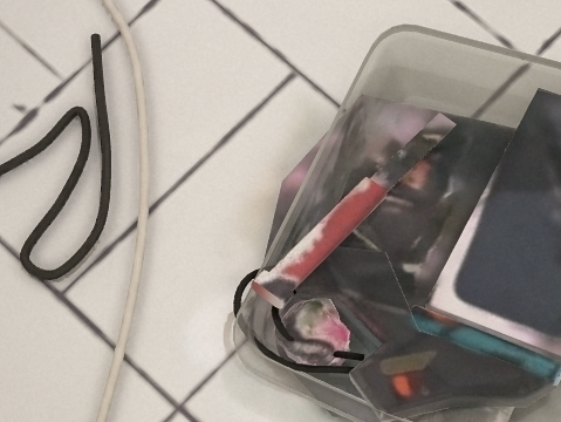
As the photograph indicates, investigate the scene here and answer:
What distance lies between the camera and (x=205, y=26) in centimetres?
113.3

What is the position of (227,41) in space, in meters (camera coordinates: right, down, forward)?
(-0.033, -0.105, 1.128)

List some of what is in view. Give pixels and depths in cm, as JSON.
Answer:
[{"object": "dark rectangular slab", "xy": [529, 217], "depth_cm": 103.0}, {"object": "black cable", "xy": [61, 198], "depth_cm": 109.0}]

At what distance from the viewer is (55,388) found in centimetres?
105.2

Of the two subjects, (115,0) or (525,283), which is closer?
(525,283)

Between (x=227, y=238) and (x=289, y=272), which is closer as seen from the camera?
(x=289, y=272)

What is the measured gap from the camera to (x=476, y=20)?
111.8 centimetres

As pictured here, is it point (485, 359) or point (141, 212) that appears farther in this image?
point (141, 212)

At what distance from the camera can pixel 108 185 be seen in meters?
1.084

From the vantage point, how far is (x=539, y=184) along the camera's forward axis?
103.7cm

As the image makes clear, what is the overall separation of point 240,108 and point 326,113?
0.052m

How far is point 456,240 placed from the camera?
1043 mm

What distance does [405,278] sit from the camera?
1036mm

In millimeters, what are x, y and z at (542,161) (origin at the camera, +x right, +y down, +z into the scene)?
(151, -29, 1042)

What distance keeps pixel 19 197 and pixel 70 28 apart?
0.116 metres

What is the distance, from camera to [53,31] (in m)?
1.141

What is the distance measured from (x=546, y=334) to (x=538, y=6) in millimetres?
227

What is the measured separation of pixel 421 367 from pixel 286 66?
22.5cm
